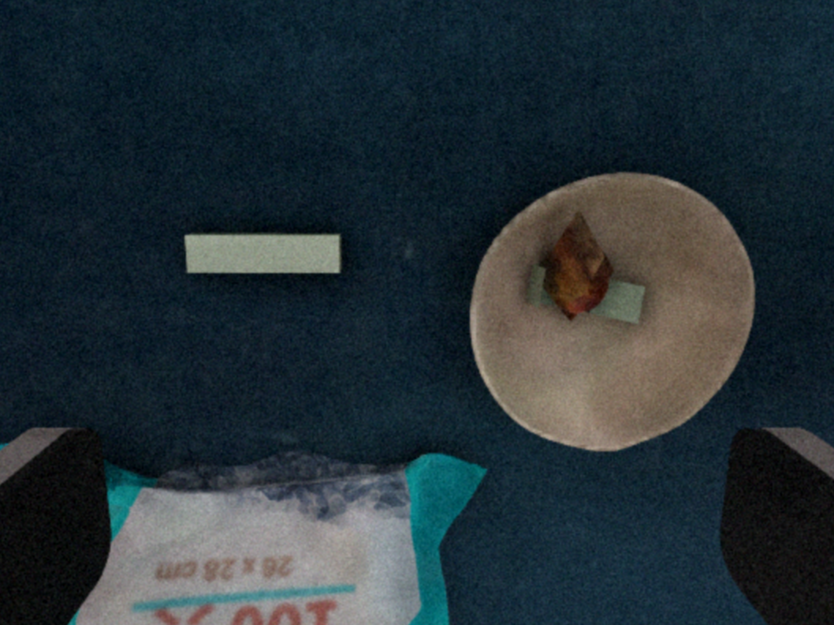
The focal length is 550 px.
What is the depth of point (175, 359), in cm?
29.5
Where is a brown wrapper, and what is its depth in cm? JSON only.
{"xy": [580, 276], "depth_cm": 25.4}
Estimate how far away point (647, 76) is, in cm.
26.7
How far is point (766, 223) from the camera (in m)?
0.28
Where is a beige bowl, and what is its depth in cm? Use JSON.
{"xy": [631, 368], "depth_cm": 26.5}
